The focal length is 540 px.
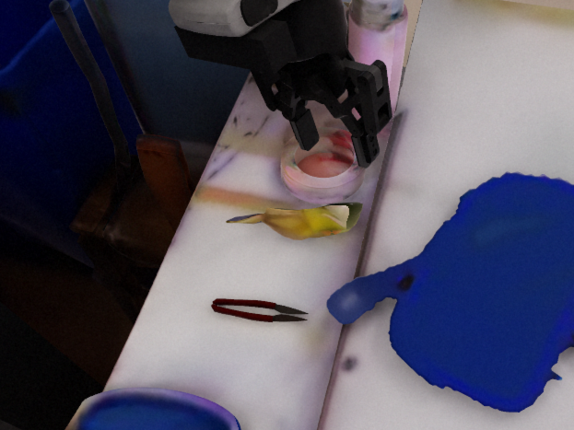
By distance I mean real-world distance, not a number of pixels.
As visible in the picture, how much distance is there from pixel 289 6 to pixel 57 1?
1.842 ft

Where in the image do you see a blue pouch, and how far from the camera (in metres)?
[482, 323], 0.537 metres

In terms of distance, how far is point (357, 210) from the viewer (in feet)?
2.089

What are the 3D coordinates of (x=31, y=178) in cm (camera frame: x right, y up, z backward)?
(-47.6, 7.2, -109.8)

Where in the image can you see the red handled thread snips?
[251, 302]

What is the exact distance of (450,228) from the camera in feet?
1.959

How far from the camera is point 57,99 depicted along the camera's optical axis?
101.8 cm

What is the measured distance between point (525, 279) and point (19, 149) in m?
0.890

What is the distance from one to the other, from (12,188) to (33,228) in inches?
7.95

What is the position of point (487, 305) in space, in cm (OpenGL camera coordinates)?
(20.8, -9.4, -54.7)

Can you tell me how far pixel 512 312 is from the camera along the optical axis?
54.1 centimetres

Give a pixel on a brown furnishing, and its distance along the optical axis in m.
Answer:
(121,241), 1.086 m

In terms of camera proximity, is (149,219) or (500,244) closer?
(500,244)

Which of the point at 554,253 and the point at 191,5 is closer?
the point at 191,5

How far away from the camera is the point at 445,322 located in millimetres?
540

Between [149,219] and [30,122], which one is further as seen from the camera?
[149,219]

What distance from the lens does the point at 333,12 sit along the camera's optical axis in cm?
39.9

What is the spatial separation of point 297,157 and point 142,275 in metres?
0.854

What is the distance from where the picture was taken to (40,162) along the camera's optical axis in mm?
1065

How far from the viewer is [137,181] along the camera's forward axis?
115.2 centimetres
